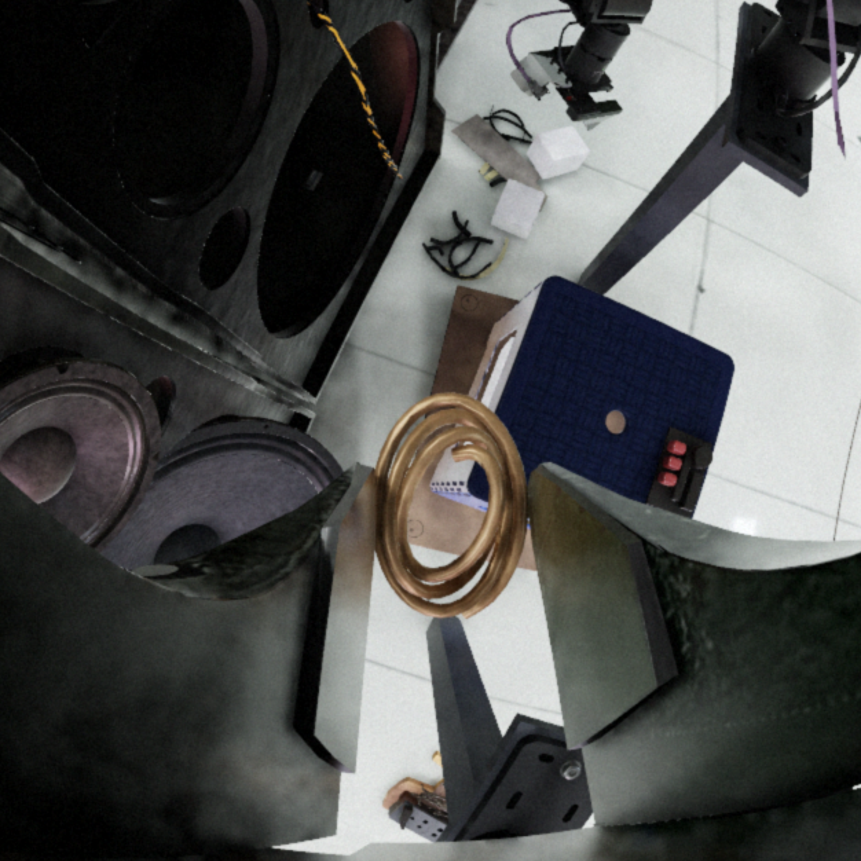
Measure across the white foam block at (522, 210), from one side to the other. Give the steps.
Physical size ~ 6.8 cm
Opposite edges: (499, 201), (536, 216)
Apparent size = sqrt((536 - 499)**2 + (216 - 201)**2) = 40 px
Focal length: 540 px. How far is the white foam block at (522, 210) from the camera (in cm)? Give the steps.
Depth = focal length * physical size / apparent size = 540 * 6.8 / 40 = 91.8 cm
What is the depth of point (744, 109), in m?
0.328
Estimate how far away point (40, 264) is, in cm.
20.4
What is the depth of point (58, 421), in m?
0.260
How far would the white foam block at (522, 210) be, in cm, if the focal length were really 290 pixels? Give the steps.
Depth = focal length * physical size / apparent size = 290 * 6.8 / 40 = 49.3 cm
